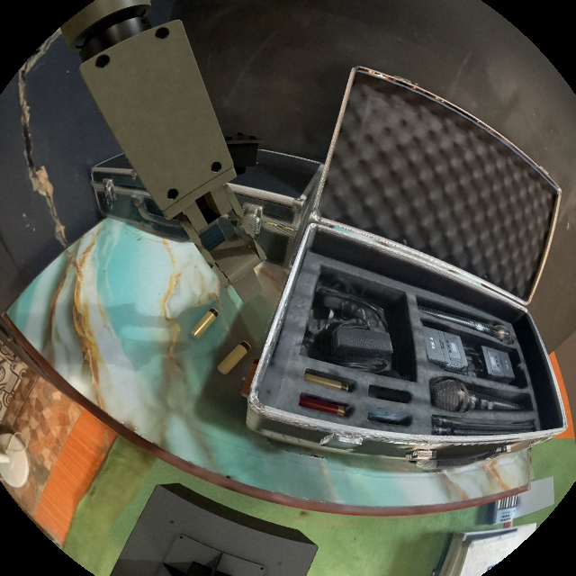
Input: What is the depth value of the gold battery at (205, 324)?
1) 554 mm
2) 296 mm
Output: 2) 296 mm
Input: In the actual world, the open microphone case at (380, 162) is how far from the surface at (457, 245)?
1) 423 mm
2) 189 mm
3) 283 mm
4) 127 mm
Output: 2) 189 mm
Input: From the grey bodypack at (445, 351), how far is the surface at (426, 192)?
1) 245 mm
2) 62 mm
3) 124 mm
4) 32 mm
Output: 1) 245 mm
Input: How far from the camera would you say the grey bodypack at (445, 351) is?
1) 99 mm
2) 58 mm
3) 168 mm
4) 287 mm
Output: 4) 287 mm
